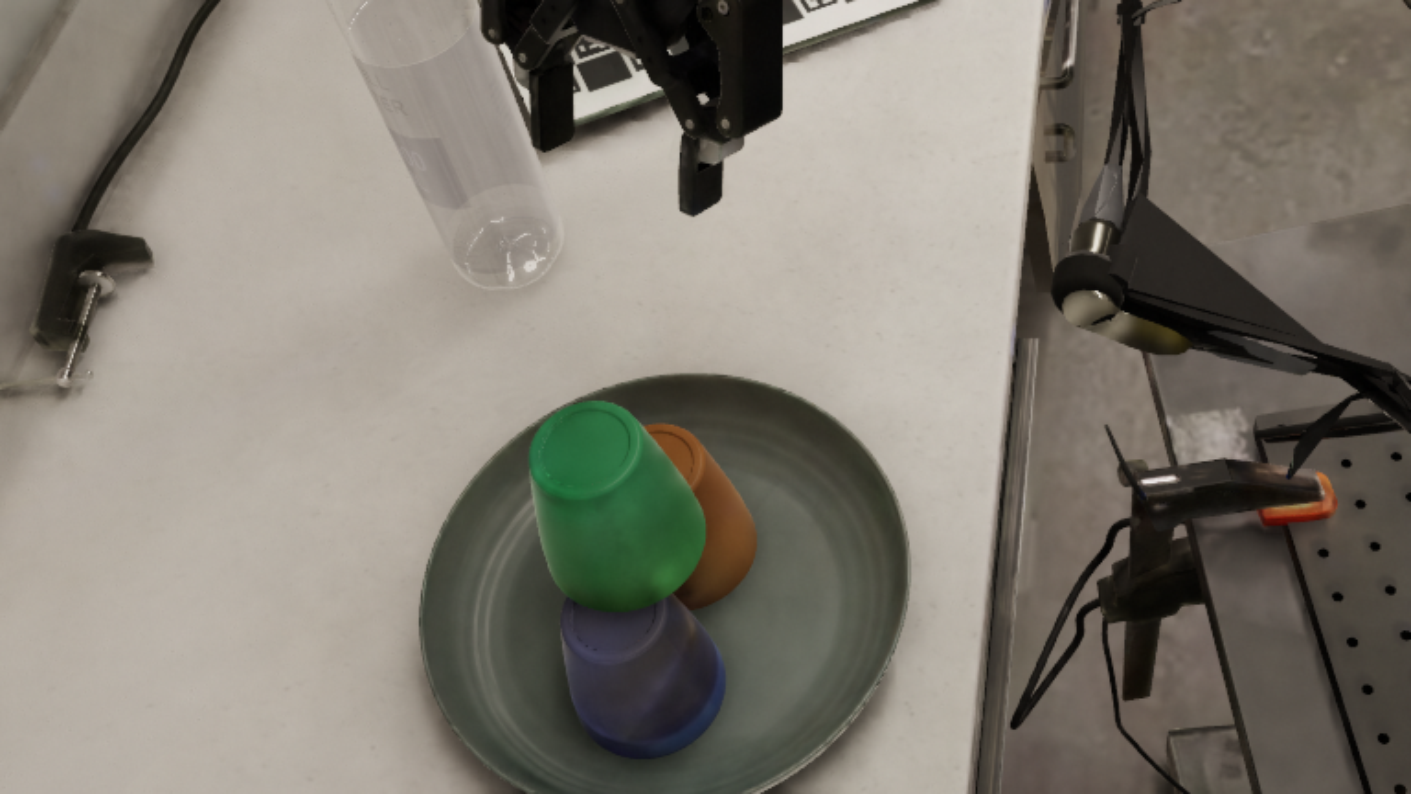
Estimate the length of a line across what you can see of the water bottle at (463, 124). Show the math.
Actual span ≈ 7.1 cm
Edges: (400, 155), (515, 99)
Span in the image = √((515 − 400)² + (155 − 99)²) = 128 px
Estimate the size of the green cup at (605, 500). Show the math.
Actual span ≈ 10.0 cm
Edges: (560, 410), (656, 602)
Span in the image = √((656 − 560)² + (602 − 410)²) = 215 px
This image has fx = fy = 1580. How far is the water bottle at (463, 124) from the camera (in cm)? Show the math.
Depth = focal length × actual span / span in the image = 1580 × 7.1 / 128 = 87.6 cm
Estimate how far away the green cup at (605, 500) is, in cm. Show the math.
Depth = focal length × actual span / span in the image = 1580 × 10.0 / 215 = 73.5 cm
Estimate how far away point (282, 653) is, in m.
0.847
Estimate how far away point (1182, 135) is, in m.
2.080
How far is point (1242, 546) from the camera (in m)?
0.820
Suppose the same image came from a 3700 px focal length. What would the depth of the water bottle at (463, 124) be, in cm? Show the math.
Depth = focal length × actual span / span in the image = 3700 × 7.1 / 128 = 205.2 cm
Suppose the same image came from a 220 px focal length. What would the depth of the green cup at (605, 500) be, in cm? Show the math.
Depth = focal length × actual span / span in the image = 220 × 10.0 / 215 = 10.2 cm
